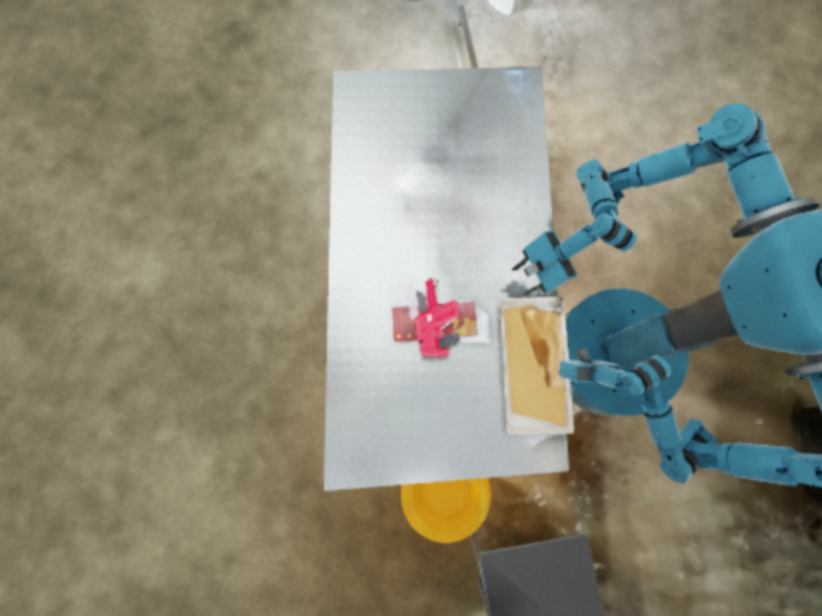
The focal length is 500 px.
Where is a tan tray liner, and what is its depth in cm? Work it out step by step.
Location: (529, 375)
Edge pixels: (531, 306), (540, 419)
Apparent size = √((540 − 531)² + (419 − 306)²) = 113 px
True size ≈ 34.2 cm
Depth = focal length × true size ÷ apparent size = 500 × 34.2 ÷ 113 = 151.3 cm
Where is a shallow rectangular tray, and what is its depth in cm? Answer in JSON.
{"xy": [537, 428], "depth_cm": 147.0}
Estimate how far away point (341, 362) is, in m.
1.546
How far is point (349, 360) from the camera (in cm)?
154.7
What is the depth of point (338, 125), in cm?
171.5
